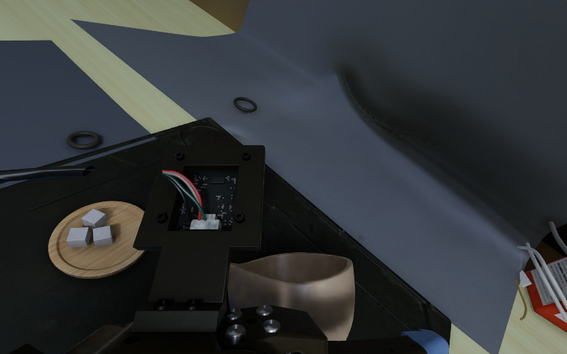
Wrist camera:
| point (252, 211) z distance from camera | 89 mm |
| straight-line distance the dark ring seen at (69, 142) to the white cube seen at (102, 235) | 113 mm |
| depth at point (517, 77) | 344 mm |
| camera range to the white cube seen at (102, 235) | 168 mm |
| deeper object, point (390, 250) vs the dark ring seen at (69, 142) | Point (390, 250) |
